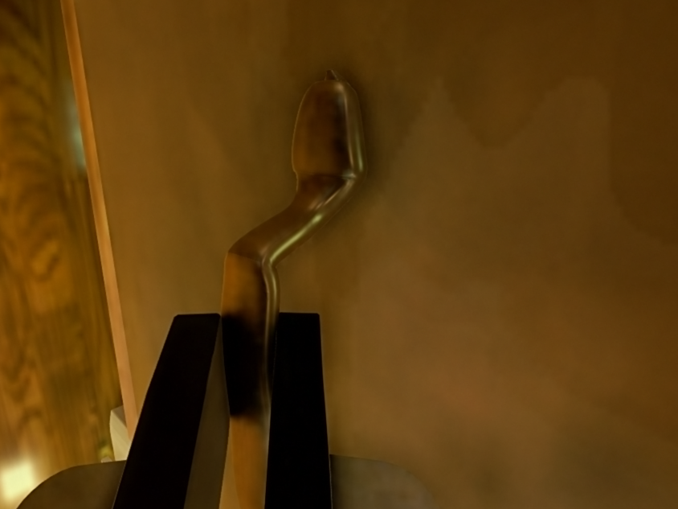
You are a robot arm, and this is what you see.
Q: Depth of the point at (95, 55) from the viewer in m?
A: approx. 0.154 m
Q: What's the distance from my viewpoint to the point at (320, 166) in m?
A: approx. 0.079 m
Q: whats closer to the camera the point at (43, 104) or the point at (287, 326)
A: the point at (287, 326)
